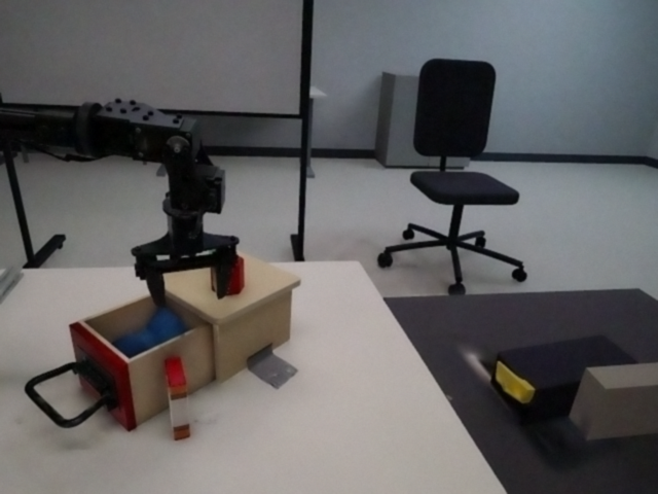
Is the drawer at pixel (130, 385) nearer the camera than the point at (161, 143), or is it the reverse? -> Between the drawer at pixel (130, 385) and the point at (161, 143), the one that comes first in depth is the point at (161, 143).
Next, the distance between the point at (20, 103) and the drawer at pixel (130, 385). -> distance from the point at (20, 103) to the drawer at pixel (130, 385) is roughly 1954mm
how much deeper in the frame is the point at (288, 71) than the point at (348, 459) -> From the viewpoint, the point at (288, 71) is farther than the point at (348, 459) by approximately 1543mm.
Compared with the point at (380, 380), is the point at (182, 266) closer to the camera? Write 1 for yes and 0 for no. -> 1
